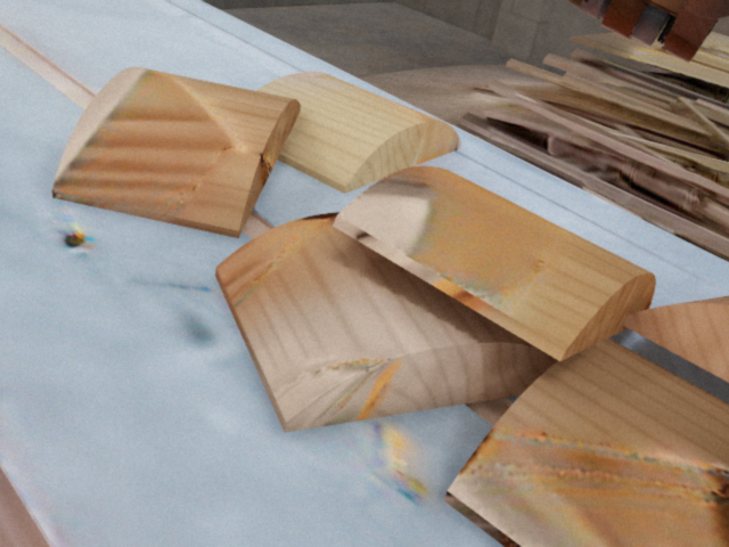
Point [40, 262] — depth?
That's 321 mm.
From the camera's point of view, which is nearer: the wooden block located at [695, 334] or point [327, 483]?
It's point [327, 483].
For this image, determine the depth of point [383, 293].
Close to 291 mm.
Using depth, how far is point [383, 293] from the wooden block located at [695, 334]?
117 mm
